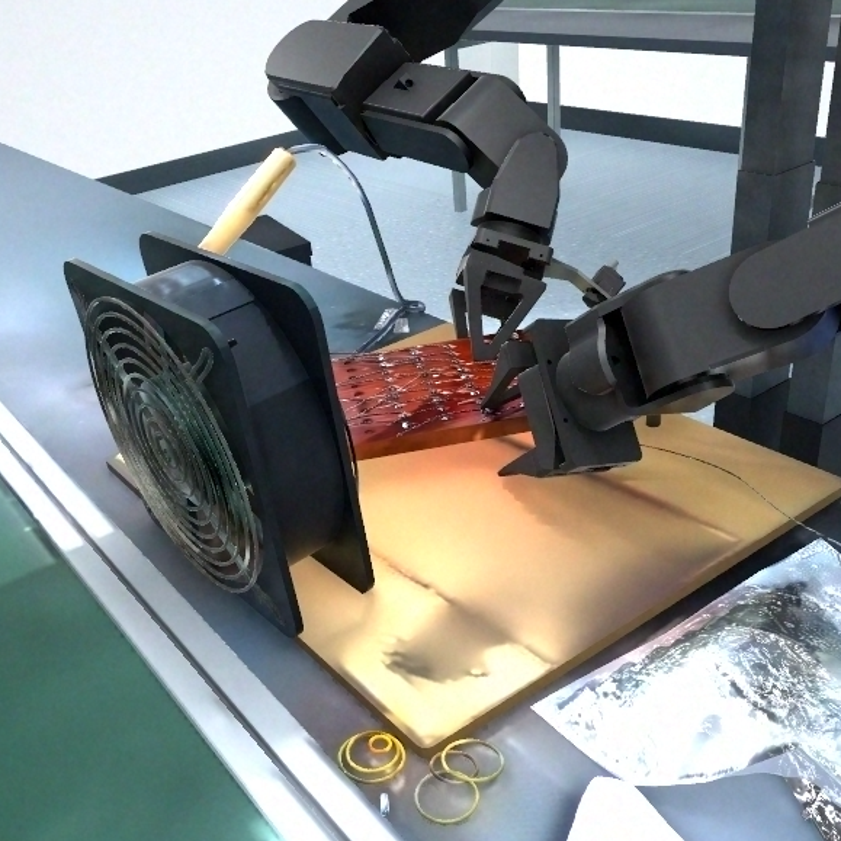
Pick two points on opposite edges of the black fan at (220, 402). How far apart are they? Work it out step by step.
True span ≈ 25.3 cm
Edge pixels: (177, 239), (283, 634)
Span in pixels = √((283 - 177)² + (634 - 239)²) = 409 px
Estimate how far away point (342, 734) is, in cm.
51.6
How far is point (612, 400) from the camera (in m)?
0.58
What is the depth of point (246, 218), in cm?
89.1
